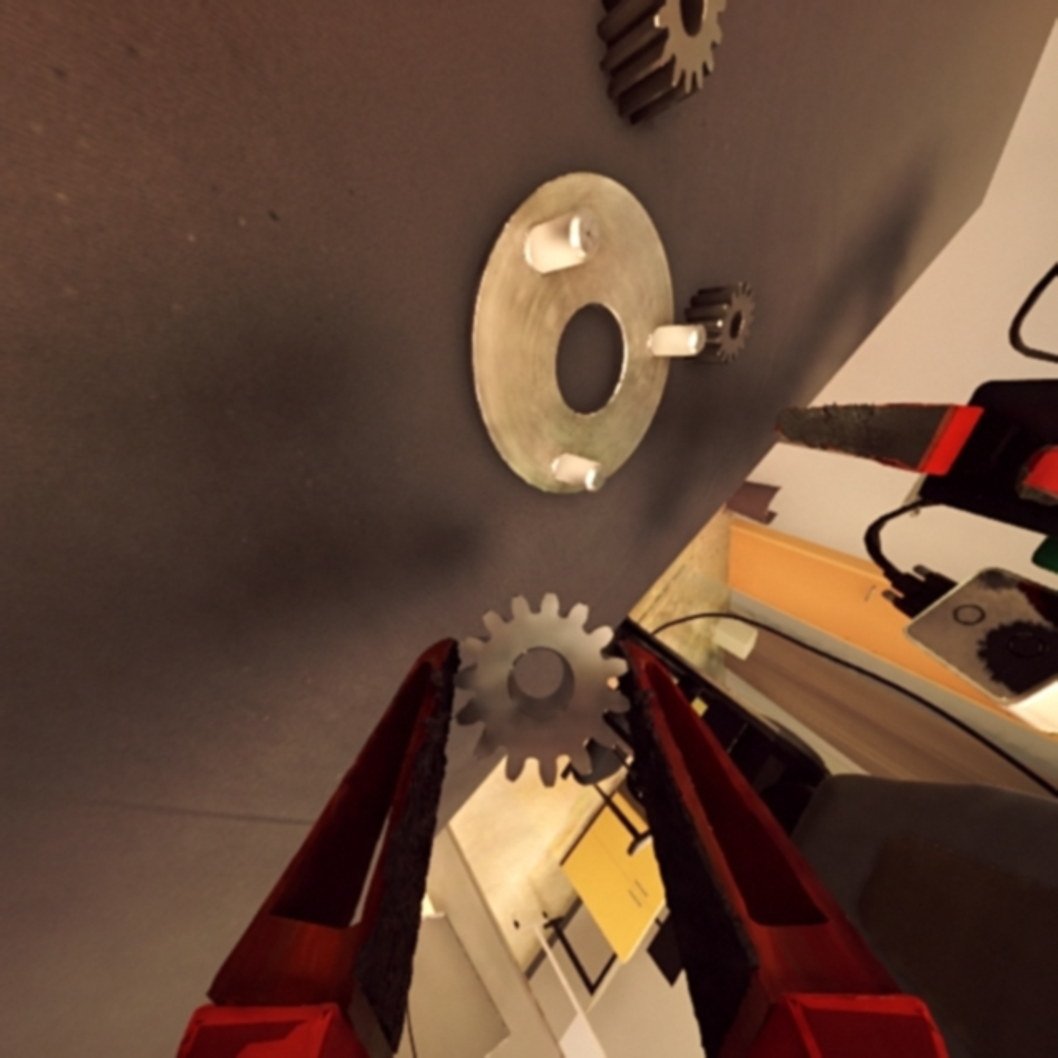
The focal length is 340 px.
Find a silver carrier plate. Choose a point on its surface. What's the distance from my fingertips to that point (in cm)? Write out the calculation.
Where the fingertips would meet: pixel (537, 661), depth ≈ 9.7 cm
Silver carrier plate: pixel (541, 260), depth ≈ 12.8 cm
Ahead = object depth − fingertip depth = 12.8 − 9.7 = 3.1 cm
Right of the fingertips ≈ 0.2 cm
Down from the fingertips ≈ -13.9 cm
Distance = √(ahead² + right² + down²) = √(3.1² + 0.2² + (-13.9)²) = 14.2 cm
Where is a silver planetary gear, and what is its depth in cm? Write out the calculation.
Location: (643, 48)
Opposite edges: (600, 62), (713, 62)
Apparent span = 713 − 600 = 113 px
Real span ≈ 4.4 cm
Distance from the camera = focal length × real span / apparent span = 340 × 4.4 / 113 = 13.2 cm
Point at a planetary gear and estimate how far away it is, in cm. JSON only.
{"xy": [559, 728], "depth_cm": 7.7}
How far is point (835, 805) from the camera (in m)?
0.350
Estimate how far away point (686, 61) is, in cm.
12.3
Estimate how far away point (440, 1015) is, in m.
1.073
